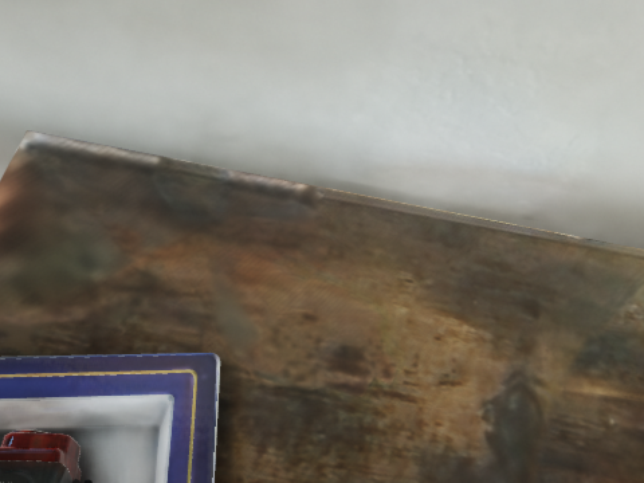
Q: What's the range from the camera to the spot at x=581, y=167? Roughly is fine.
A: 0.25 meters or so.
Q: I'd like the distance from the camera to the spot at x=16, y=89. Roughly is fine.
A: Roughly 0.28 meters from the viewpoint.
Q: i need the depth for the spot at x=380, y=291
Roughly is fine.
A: Around 0.28 meters.
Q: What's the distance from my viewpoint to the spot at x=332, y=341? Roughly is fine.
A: Estimated at 0.26 meters.
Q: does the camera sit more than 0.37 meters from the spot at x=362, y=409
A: nope
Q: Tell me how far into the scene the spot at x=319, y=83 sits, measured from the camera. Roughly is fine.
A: Depth: 0.23 meters.
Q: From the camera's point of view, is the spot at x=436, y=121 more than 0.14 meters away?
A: yep
